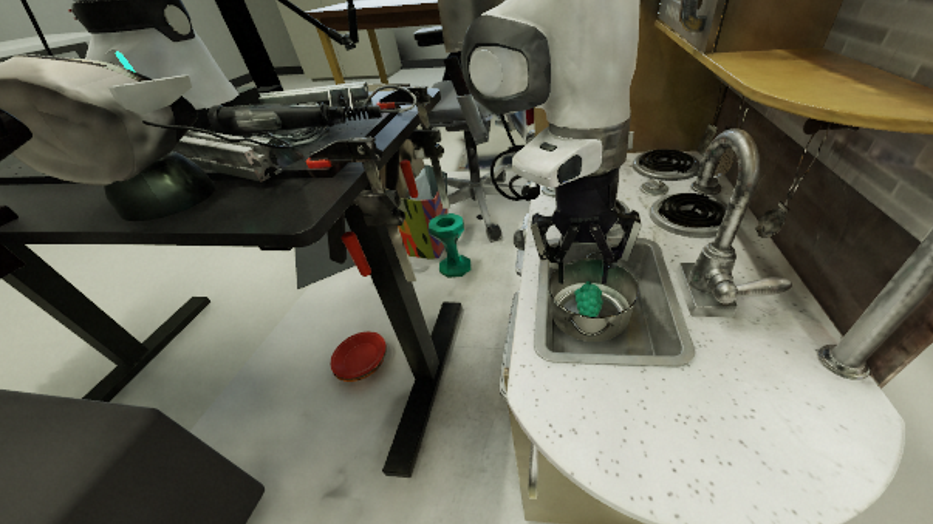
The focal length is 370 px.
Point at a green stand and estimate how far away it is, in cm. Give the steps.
Position in the image: (452, 231)
Opposite edges: (444, 213), (455, 276)
Span in the image = sqrt((455 - 444)^2 + (276 - 213)^2) = 64 px
Physical span ≈ 24.4 cm
Depth = focal length * physical span / span in the image = 370 * 24.4 / 64 = 141.1 cm
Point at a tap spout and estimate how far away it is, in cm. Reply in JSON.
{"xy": [731, 223], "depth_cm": 41.3}
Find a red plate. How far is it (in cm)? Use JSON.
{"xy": [347, 359], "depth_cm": 116.4}
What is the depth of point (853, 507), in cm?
30.2
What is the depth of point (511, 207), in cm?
183.1
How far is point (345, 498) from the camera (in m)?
0.88
